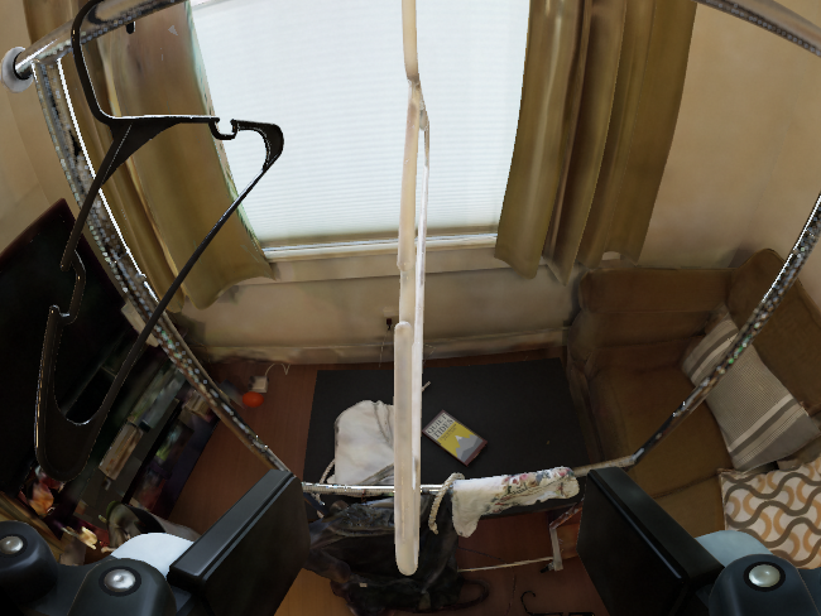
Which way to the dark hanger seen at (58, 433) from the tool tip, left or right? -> left
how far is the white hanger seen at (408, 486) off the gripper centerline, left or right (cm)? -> left 1.2 centimetres
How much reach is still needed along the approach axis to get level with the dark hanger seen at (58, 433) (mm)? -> 58 millimetres
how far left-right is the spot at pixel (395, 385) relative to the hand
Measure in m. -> left 0.017 metres
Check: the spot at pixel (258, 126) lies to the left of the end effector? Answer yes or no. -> yes
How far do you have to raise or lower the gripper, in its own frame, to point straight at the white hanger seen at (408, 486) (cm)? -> down 2.6 centimetres
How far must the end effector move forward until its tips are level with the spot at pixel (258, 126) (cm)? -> 27.7 centimetres
